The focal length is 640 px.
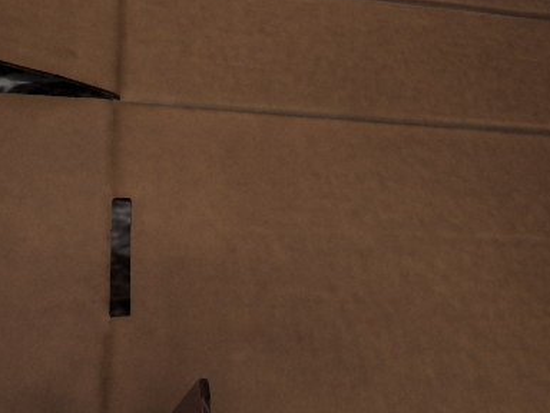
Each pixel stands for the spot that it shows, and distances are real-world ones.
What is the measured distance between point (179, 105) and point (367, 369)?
8.0cm

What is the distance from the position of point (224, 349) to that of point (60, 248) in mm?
40

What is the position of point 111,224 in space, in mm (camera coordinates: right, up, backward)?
(-36, -4, -139)

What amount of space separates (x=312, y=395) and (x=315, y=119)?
0.076 meters

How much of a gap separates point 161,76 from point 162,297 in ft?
0.212

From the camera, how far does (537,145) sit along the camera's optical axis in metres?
0.187

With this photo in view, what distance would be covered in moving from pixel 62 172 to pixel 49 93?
0.028 metres

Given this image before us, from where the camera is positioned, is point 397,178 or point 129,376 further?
point 397,178

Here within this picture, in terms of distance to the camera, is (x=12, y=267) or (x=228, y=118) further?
(x=228, y=118)

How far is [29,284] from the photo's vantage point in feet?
0.411

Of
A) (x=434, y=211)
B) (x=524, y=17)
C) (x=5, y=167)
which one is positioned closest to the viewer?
(x=5, y=167)

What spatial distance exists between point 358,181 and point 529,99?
0.224ft

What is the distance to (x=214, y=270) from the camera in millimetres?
138

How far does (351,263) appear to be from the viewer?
14.8cm

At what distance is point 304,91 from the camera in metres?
0.178

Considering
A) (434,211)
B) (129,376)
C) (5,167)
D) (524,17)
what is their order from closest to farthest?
(129,376)
(5,167)
(434,211)
(524,17)

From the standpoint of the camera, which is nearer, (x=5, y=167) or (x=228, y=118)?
(x=5, y=167)

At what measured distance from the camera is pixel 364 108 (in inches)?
7.07

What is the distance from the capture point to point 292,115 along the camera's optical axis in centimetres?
17.2

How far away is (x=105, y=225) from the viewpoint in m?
0.138

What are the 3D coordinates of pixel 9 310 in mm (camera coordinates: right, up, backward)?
(-52, -20, -121)

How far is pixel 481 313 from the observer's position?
0.487 ft

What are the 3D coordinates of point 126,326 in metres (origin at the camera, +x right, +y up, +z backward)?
(-0.030, -0.024, -0.125)
